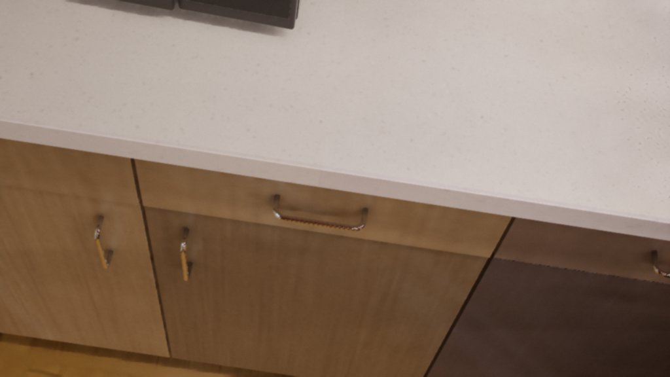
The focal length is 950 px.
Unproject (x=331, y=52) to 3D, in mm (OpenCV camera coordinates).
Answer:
(-4, -146, 1024)

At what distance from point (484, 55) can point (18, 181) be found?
55.7 cm

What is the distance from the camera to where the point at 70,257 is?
1.305 m

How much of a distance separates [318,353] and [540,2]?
0.692 m

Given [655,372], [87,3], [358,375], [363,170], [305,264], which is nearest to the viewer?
[363,170]

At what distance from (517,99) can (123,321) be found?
780mm

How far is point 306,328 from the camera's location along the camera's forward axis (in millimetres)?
1429

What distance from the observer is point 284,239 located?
1174 millimetres

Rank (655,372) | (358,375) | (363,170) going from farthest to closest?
(358,375) > (655,372) > (363,170)

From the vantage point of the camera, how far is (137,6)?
103.1cm

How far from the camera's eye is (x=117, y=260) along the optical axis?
129.5 centimetres

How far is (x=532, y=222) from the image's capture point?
3.463 feet

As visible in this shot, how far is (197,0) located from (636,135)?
48.2 centimetres

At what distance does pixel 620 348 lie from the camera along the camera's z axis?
1.344 metres

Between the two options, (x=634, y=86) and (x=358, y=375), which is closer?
(x=634, y=86)

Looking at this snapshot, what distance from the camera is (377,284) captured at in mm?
1257

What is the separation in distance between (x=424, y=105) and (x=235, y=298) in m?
0.495

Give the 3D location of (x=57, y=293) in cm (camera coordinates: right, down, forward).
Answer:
(-41.5, 15.7, 143.0)

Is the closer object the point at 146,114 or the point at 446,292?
the point at 146,114

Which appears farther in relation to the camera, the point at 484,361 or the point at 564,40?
the point at 484,361

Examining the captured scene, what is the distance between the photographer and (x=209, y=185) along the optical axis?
3.514 ft

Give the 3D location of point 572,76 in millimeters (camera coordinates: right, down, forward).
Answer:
(259, -121, 1037)

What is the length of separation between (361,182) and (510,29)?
0.259 meters
